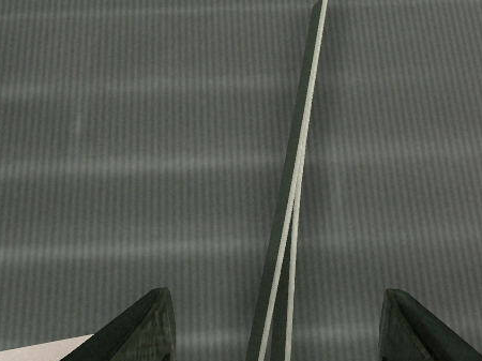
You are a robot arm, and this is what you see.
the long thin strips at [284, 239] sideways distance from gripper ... right by 2 millimeters
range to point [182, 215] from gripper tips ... 38 millimeters
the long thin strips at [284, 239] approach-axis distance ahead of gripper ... 20 millimeters
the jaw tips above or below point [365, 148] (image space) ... below
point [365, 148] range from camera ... 112 millimeters
